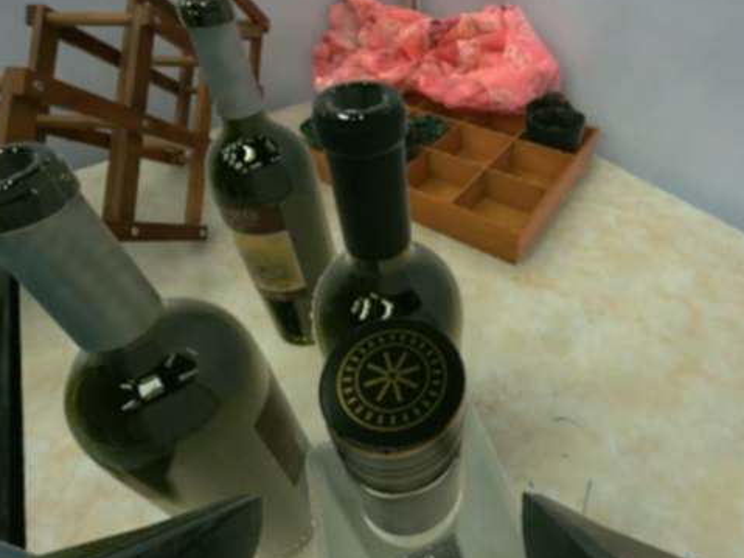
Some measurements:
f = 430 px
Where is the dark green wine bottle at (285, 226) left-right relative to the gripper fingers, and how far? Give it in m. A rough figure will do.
Left 0.10 meters
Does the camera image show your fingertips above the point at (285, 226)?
No
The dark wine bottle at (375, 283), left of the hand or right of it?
Left
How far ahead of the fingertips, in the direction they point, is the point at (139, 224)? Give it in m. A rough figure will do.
0.31 meters
